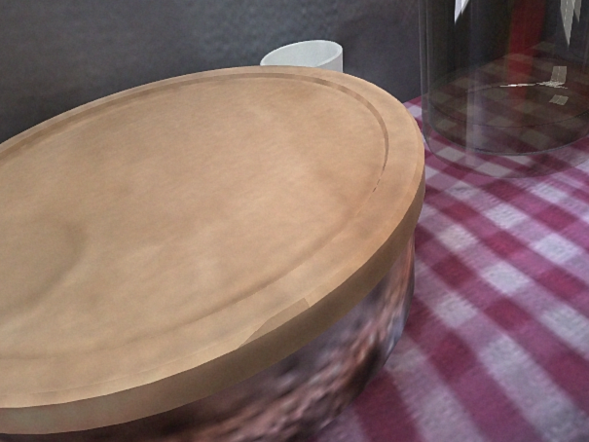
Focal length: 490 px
Distance of the spot at pixel [124, 139] from the lens? Give it in cm. Answer in a sentence.
The spot at pixel [124, 139] sits 17.1 centimetres from the camera.
Which lies at a shorter distance from the camera: the spot at pixel [303, 426] or the spot at pixel [233, 330]? Answer in a sentence.
The spot at pixel [303, 426] and the spot at pixel [233, 330] differ in depth, and the closer of them is the spot at pixel [233, 330].
dist the spot at pixel [241, 419] to the spot at pixel [291, 128]? Give it in cm. Answer in a sentence.
As the crow flies, the spot at pixel [241, 419] to the spot at pixel [291, 128] is 8.8 centimetres.
Distance of the spot at pixel [291, 128] from the lens? Give it in cm. Answer in a sentence.
In camera coordinates, the spot at pixel [291, 128] has a depth of 15.4 centimetres.
Taking depth into account, what's the distance between the spot at pixel [128, 216] and the spot at pixel [233, 330]? Give it in cm. Answer in a sentence.
The real-world distance between the spot at pixel [128, 216] and the spot at pixel [233, 330] is approximately 5.6 centimetres.
Tell me the distance from the viewpoint to the spot at pixel [312, 421]. Give it in cm. Answer in a sentence.
The distance between the camera and the spot at pixel [312, 421] comes out to 11.5 centimetres.
Need the farther of the spot at pixel [241, 419] and the spot at pixel [128, 216] from the camera. Answer in a sentence.
In terms of distance to the camera, between the spot at pixel [241, 419] and the spot at pixel [128, 216] the larger belongs to the spot at pixel [128, 216].
